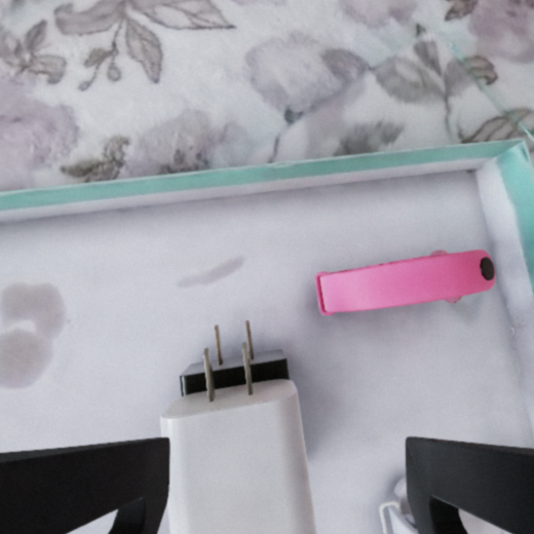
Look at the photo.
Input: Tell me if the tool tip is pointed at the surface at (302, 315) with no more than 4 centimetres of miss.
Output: yes
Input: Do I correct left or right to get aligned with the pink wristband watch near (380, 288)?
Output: right
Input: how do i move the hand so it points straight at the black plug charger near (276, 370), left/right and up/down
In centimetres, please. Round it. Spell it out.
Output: left: zero centimetres / up: one centimetre
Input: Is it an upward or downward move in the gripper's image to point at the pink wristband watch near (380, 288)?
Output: up
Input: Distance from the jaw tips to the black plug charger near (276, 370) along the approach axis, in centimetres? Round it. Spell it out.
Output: five centimetres
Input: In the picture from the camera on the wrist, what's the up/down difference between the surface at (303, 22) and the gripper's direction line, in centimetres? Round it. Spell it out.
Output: up: eighteen centimetres
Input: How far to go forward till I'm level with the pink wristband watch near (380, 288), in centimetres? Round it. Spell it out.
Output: four centimetres
